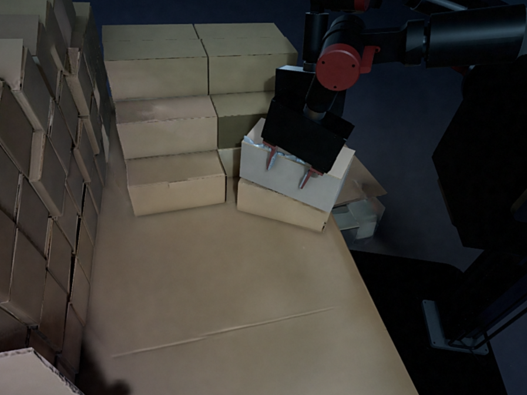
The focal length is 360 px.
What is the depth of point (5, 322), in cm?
38.8
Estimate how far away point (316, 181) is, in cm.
71.6
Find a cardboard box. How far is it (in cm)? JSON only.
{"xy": [46, 158], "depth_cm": 53.1}
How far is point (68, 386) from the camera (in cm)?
32.3
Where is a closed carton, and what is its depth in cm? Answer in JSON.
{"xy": [152, 137], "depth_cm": 80.5}
